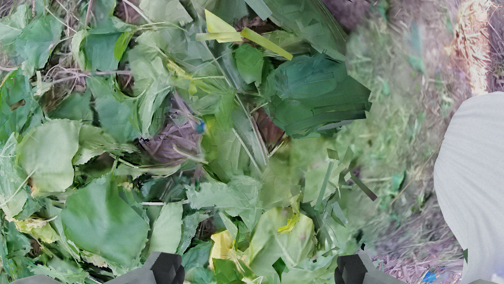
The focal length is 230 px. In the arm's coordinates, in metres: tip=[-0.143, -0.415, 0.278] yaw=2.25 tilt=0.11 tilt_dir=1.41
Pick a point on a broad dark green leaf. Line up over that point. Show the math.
Broad dark green leaf: pixel (106, 219)
Spot straight below the gripper: (250, 139)
Offset right in the image ~ -0.225 m
Offset up in the image ~ -0.094 m
Image right, in the arm's axes = (cos(yaw), sin(yaw)) = (cos(2.25), sin(2.25)) = (-0.628, 0.778)
Image up, in the arm's axes = (-sin(yaw), cos(yaw)) = (-0.778, -0.628)
Move = offset right * image right + offset up * image up = -0.225 * (-0.628, 0.778) + (-0.094) * (-0.778, -0.628) = (0.214, -0.116) m
Target = tip + move = (-0.143, -0.415) + (0.214, -0.116) = (0.071, -0.531) m
Distance to move = sqrt(0.214**2 + (-0.116)**2) = 0.243 m
Lined up already (within 0.02 m)? 0.243 >= 0.02, so no
